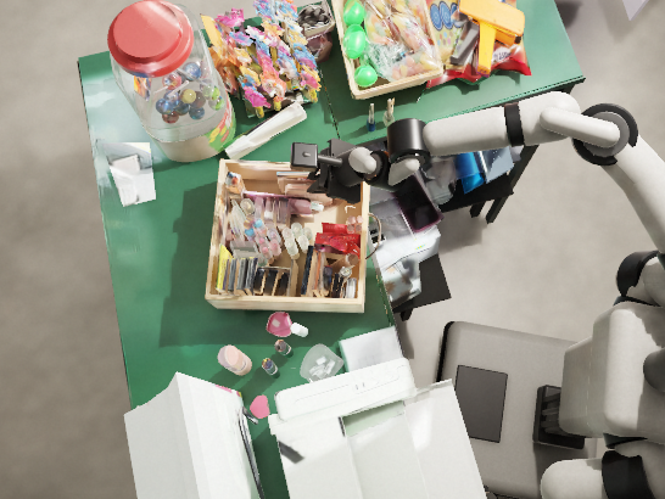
Prompt: between the clear lollipop jar at 195,79 and the orange price label gun which is further from camera
Response: The orange price label gun is further.

Prompt: is the white slip at 140,180 over 0.6 ft wide
Response: No.

